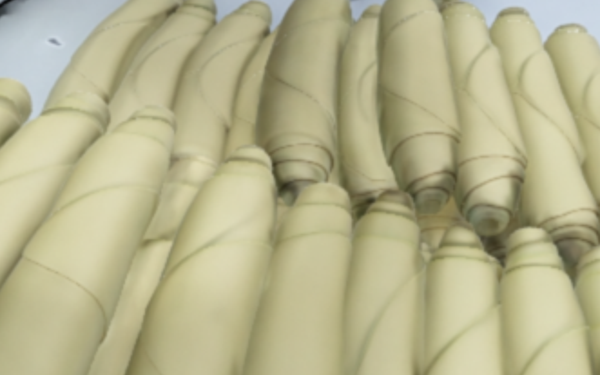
The Euclidean distance from the pale dough roll at (x=582, y=71) to the surface at (x=78, y=22) measures 12.8 inches.
Of the pale dough roll at (x=582, y=71) and the surface at (x=524, y=223), the more distant from the viewpoint is the pale dough roll at (x=582, y=71).
The distance from the camera to the surface at (x=455, y=317) is 10.8 inches.
From where the picture was taken, the surface at (x=109, y=189) is about 11.0 inches away.
Between the surface at (x=78, y=22) and the surface at (x=323, y=35), the one that comes first in depth is the surface at (x=323, y=35).
